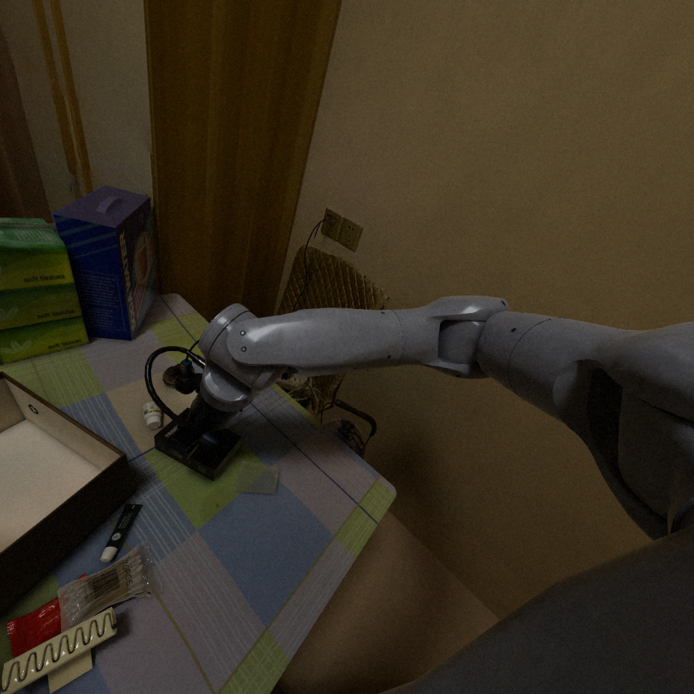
How long is the translucent plastic cup at x=261, y=478, measured along its longest visible side?

0.070 meters

Which is farther away in this picture, the translucent plastic cup at x=261, y=478 or the dark green small tube at x=118, y=531?

the translucent plastic cup

